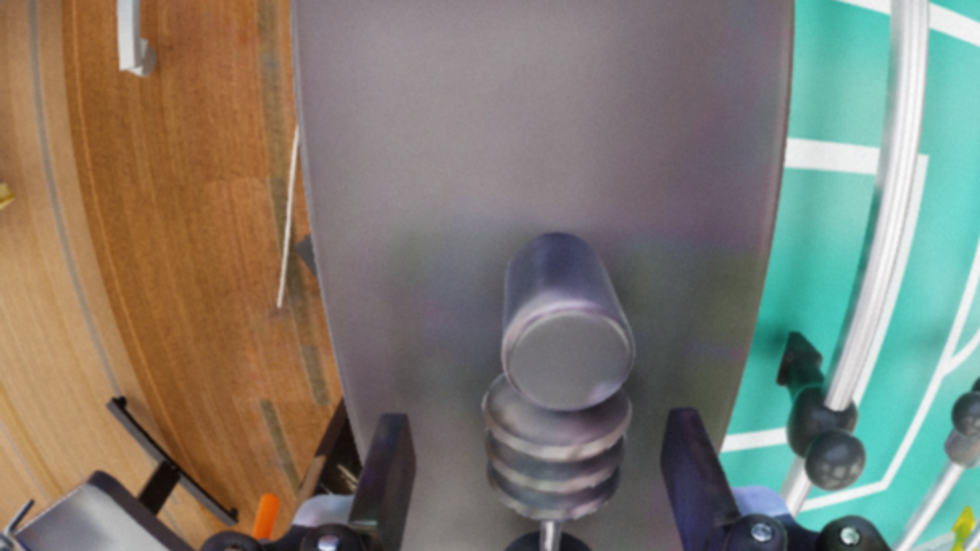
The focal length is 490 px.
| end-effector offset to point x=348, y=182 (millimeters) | 45 left, 65 up and 6 forward |
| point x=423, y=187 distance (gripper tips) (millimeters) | 69 |
